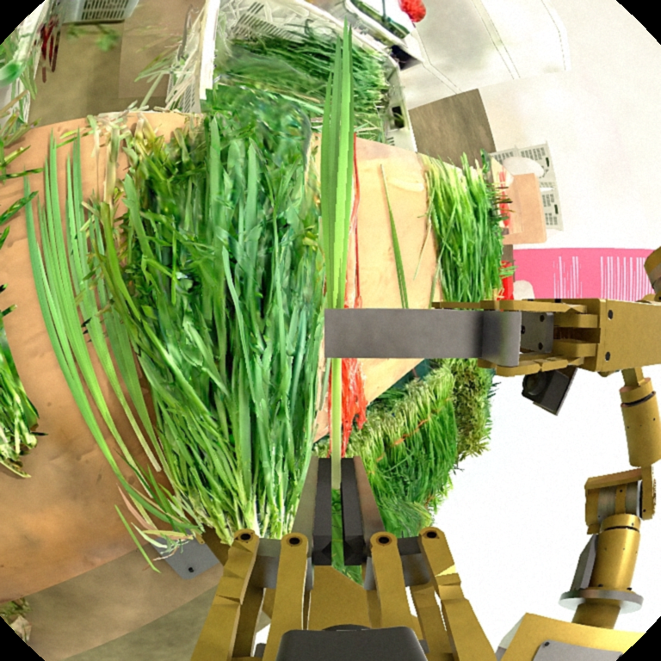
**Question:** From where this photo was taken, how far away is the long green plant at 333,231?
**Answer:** Approximately 15 cm

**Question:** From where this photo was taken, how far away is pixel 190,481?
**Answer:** Approximately 24 cm

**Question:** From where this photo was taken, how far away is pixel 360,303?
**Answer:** Approximately 45 cm

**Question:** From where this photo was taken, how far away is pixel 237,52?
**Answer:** Approximately 48 cm

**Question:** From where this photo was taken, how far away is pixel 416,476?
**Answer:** Approximately 121 cm

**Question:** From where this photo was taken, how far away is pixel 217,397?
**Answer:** Approximately 23 cm

